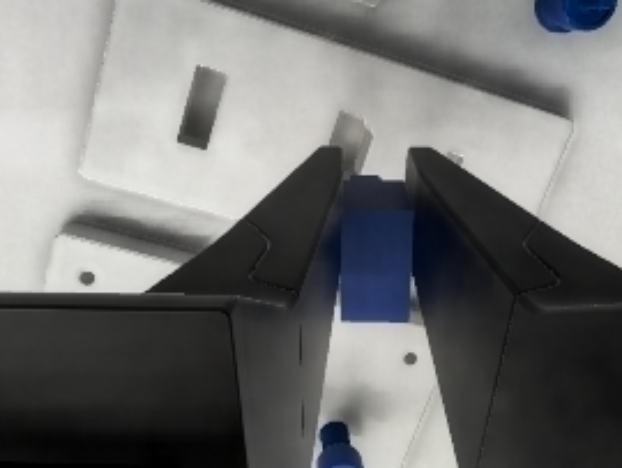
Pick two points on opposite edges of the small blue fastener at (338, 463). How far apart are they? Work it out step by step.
Physical size ≈ 1.3 cm
Edge pixels: (315, 463), (363, 463)
Size in the image = 363 − 315 = 48 px
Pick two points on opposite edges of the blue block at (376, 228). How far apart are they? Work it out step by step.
Physical size ≈ 2.7 cm
Edge pixels: (373, 322), (379, 175)
Size in the image = √((379 − 373)² + (322 − 175)²) = 147 px
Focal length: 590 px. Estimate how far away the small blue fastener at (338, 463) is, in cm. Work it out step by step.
Depth = focal length × physical size ÷ size in the image = 590 × 1.3 ÷ 48 = 16.0 cm
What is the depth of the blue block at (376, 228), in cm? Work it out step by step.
Depth = focal length × physical size ÷ size in the image = 590 × 2.7 ÷ 147 = 10.8 cm
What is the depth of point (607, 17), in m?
0.137
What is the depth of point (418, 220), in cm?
9.3
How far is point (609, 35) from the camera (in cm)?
15.3
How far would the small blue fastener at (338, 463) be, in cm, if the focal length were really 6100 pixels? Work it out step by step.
Depth = focal length × physical size ÷ size in the image = 6100 × 1.3 ÷ 48 = 165.2 cm
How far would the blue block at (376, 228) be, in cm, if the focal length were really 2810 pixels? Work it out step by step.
Depth = focal length × physical size ÷ size in the image = 2810 × 2.7 ÷ 147 = 51.6 cm
